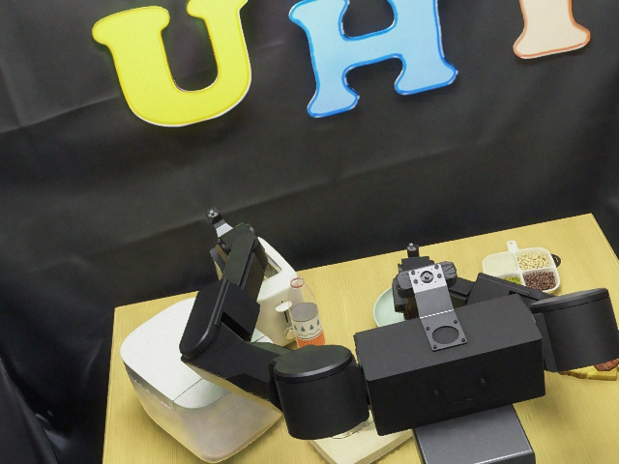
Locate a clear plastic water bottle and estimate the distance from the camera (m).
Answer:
[305, 326], 2.218 m

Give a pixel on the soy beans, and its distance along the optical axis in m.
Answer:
[529,261], 2.417 m

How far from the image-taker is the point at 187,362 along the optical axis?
1863 millimetres

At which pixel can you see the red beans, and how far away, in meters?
(541, 284), 2.336 meters

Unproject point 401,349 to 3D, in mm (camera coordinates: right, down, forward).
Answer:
(135, 172, 1534)

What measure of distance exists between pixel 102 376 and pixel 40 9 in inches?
38.49

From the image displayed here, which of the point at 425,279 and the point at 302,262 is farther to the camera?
the point at 302,262

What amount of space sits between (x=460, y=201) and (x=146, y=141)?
79.3 cm

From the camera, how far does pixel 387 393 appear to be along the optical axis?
1513 mm

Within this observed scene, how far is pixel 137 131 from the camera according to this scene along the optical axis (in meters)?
2.353

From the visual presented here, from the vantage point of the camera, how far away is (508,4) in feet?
7.761

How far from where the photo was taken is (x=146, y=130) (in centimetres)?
235.8

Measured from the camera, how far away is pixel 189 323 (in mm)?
1907

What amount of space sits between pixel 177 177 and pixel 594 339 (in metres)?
1.202

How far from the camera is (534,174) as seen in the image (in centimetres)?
256.4

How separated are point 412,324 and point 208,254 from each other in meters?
1.076

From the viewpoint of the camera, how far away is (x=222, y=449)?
205.5cm

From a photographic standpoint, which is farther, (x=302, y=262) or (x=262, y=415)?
(x=302, y=262)

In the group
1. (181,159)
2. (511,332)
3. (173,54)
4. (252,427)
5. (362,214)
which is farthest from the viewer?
(362,214)

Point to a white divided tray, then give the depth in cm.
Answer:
[512,249], 244.8 cm

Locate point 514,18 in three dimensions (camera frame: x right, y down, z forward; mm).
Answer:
(466, -485, 2383)
